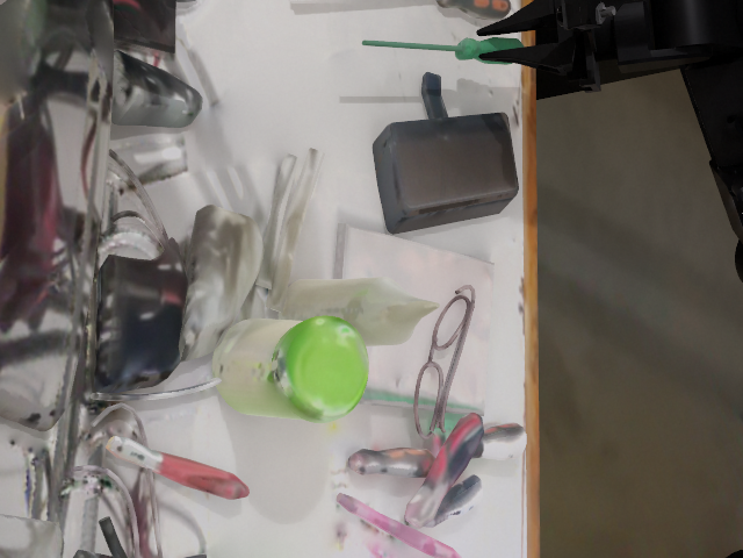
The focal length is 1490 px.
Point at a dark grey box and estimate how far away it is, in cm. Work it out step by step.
Position in the image: (480, 159)
Opposite edges: (427, 72), (456, 221)
Span in the image = √((456 − 427)² + (221 − 72)²) = 152 px
True span ≈ 13.8 cm
Distance = focal length × true span ÷ span in the image = 1490 × 13.8 ÷ 152 = 135.3 cm
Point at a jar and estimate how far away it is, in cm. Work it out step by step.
Position in the image: (265, 364)
Opposite edges: (212, 369), (368, 369)
Span in the image = 368 − 212 = 156 px
True span ≈ 12.1 cm
Distance = focal length × true span ÷ span in the image = 1490 × 12.1 ÷ 156 = 115.6 cm
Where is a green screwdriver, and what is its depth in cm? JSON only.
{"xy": [473, 49], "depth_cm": 130.8}
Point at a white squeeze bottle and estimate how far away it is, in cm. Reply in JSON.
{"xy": [359, 299], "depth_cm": 113.8}
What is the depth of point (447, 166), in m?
1.331
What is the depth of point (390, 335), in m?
1.143
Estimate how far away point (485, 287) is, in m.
1.375
